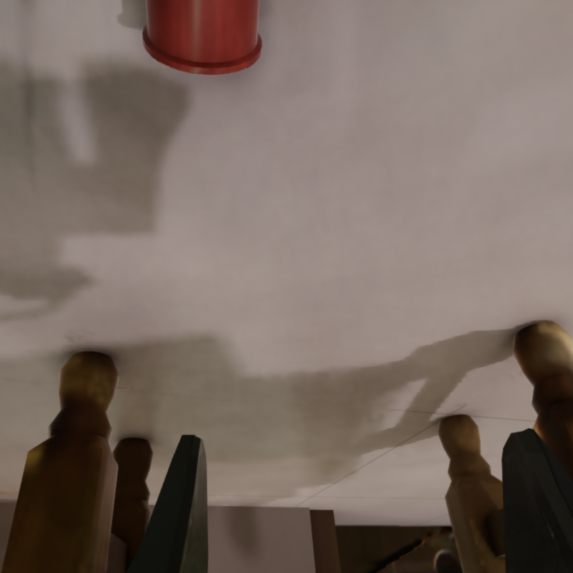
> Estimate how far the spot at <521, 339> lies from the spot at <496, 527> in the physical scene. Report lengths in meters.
Somewhere around 0.223 meters.
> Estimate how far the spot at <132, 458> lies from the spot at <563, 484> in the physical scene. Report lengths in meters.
Somewhere around 0.576 meters.
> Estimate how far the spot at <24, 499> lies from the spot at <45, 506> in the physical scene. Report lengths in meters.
Somewhere around 0.017 meters.
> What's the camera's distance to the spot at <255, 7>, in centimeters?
Around 17.9 centimeters.
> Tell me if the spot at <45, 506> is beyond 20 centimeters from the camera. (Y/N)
Y
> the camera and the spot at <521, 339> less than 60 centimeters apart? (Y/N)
Y
